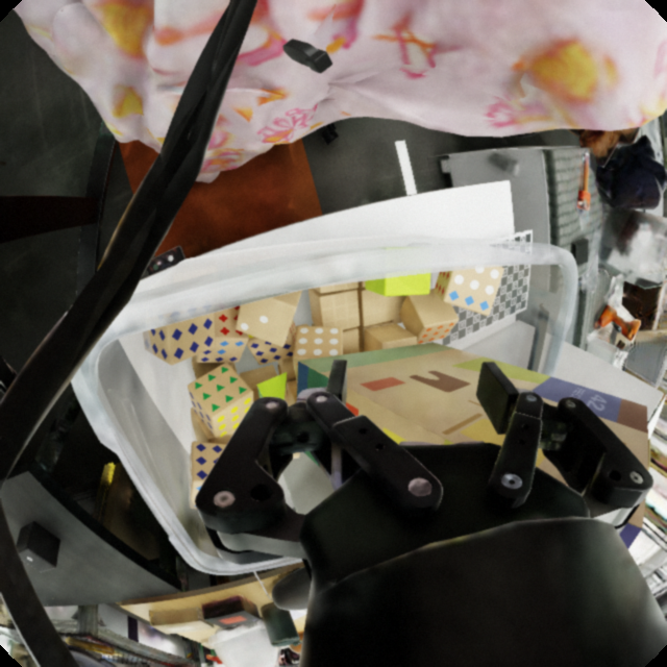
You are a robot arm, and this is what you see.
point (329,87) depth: 171mm
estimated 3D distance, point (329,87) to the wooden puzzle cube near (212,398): 305mm
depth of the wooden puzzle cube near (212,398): 312mm
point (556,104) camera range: 109mm
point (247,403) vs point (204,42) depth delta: 237mm
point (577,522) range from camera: 33mm
